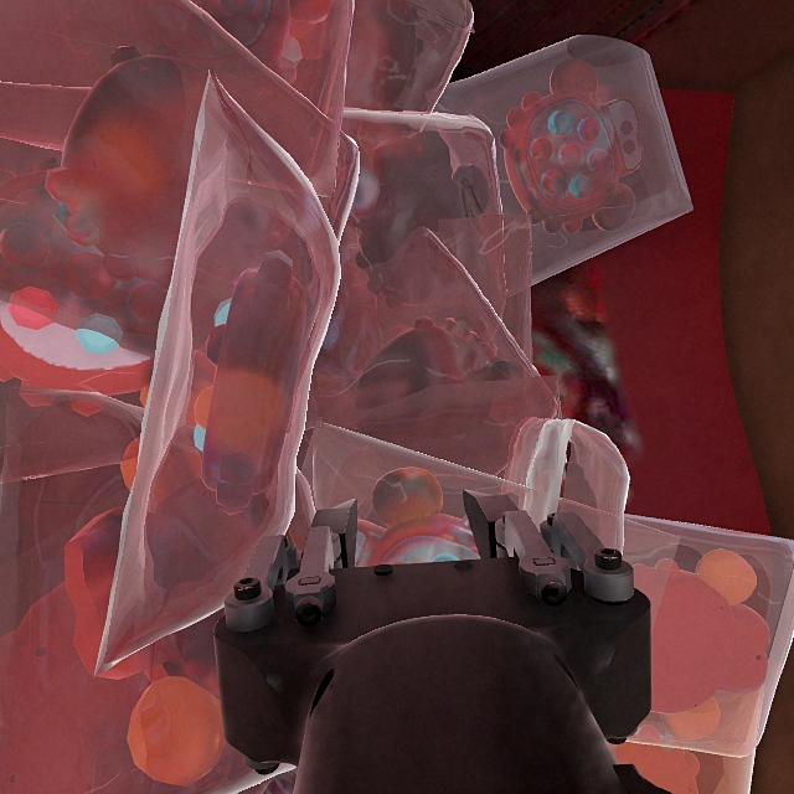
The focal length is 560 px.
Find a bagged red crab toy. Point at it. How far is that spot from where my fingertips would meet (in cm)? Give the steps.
Where the fingertips would meet: pixel (410, 501), depth: about 23.5 cm
Bagged red crab toy: pixel (565, 159), depth: about 35.6 cm
Forward = object depth - fingertip depth = 35.6 - 23.5 = 12.1 cm
Right of the fingertips: about 10.2 cm
Down from the fingertips: about -19.6 cm
Distance = sqrt(forward^2 + right^2 + down^2) = sqrt(12.1^2 + 10.2^2 + (-19.6)^2) = 25.2 cm
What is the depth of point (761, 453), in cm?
36.3
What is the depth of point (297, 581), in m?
0.123
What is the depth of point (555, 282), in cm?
40.3
